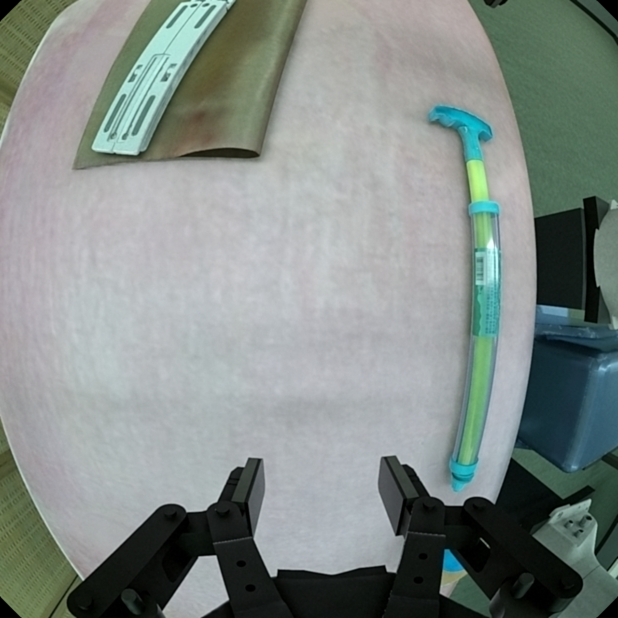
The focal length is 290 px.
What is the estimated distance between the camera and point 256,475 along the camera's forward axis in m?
0.11

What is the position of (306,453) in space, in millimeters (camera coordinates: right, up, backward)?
(-3, -137, -253)

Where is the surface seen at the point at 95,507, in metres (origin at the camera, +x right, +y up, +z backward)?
(-0.283, -0.263, -0.247)

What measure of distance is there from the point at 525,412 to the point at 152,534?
56.3 centimetres

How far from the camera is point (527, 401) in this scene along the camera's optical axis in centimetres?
39.7

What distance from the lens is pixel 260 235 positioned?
0.23m

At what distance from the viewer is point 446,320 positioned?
250mm

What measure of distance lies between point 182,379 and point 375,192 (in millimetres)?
238

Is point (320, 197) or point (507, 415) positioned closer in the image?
point (320, 197)

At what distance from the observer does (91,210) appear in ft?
0.72

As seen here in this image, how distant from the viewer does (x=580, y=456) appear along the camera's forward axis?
261mm

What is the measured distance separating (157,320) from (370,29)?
0.39 meters

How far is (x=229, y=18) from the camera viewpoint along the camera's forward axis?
7.87 inches

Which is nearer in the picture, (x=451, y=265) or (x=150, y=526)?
(x=150, y=526)

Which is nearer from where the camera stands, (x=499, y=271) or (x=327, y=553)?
(x=499, y=271)

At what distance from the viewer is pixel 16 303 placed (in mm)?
220

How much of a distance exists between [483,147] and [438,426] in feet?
0.97

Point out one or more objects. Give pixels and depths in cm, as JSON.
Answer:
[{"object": "white folded laptop stand", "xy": [154, 79], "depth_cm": 19.4}, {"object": "long tubular toy", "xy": [479, 369], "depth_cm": 22.9}]
